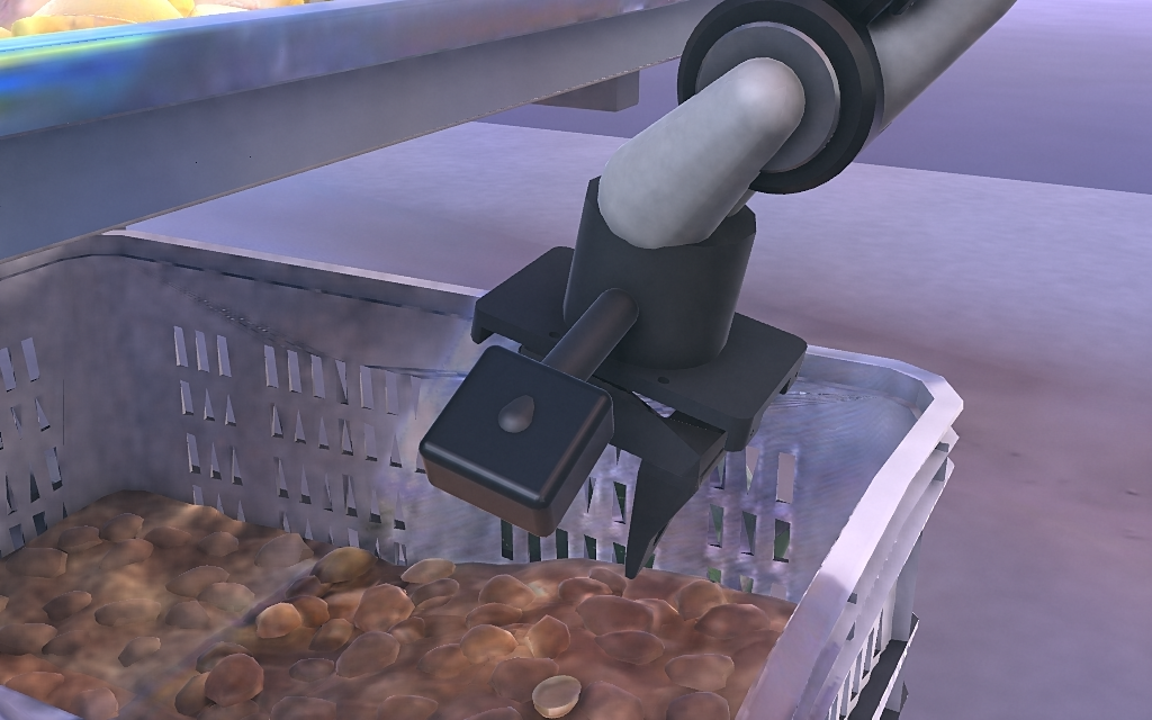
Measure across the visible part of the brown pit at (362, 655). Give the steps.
Real size ≈ 3.2 cm
Edge pixels: (336, 669), (395, 639)
Apparent size = √((395 − 336)² + (669 − 639)²) = 66 px
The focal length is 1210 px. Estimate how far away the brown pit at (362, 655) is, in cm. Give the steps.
Depth = focal length × real size / apparent size = 1210 × 3.2 / 66 = 58.7 cm
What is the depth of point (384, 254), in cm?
166.7
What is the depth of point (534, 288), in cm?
42.3
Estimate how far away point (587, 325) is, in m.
0.364
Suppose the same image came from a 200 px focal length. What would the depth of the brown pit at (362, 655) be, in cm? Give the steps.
Depth = focal length × real size / apparent size = 200 × 3.2 / 66 = 9.7 cm
